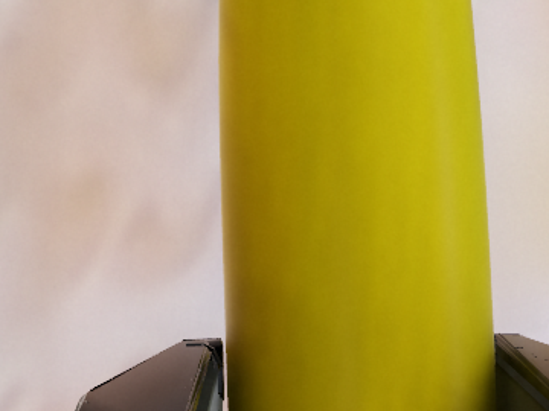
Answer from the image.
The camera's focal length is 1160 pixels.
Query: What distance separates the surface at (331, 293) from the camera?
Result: 86 mm
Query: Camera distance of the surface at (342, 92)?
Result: 87 mm
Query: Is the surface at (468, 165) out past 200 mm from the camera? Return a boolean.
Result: False
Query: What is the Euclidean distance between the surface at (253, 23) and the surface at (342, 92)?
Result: 10 mm
